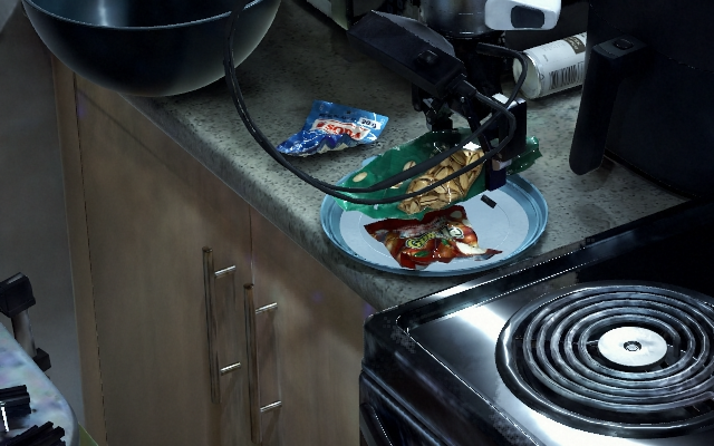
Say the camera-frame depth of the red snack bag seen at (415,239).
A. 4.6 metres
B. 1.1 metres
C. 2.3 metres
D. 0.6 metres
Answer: C
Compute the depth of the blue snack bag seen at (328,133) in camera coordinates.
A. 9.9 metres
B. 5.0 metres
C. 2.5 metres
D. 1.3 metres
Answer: C
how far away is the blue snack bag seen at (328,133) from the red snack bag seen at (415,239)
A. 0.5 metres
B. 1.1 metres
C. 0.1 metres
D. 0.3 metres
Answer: D
